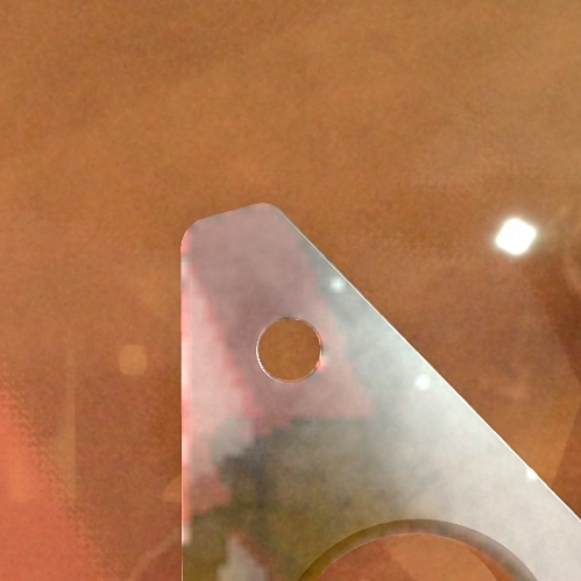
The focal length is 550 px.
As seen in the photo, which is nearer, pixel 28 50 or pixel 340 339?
pixel 340 339

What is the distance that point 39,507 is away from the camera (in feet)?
0.489

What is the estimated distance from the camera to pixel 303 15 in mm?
158

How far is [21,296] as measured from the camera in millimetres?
150

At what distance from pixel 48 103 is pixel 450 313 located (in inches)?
4.96

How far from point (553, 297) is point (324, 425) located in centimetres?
10.9

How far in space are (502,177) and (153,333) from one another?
10.7 centimetres

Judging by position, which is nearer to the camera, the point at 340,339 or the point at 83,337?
the point at 340,339

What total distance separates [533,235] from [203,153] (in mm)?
96

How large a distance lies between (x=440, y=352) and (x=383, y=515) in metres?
0.085

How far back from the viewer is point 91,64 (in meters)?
0.153

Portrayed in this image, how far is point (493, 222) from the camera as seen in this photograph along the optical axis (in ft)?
0.529

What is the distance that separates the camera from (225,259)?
0.081 metres

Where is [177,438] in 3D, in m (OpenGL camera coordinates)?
(-0.033, -0.043, -0.153)

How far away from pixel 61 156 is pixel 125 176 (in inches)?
0.72

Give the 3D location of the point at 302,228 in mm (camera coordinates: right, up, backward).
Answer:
(3, 17, -157)

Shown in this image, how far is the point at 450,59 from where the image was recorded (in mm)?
161

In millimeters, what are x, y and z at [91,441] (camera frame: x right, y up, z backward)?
(-58, -44, -151)

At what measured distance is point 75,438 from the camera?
0.150 metres

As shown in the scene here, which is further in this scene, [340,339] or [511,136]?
[511,136]

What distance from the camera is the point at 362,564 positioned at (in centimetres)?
15.6
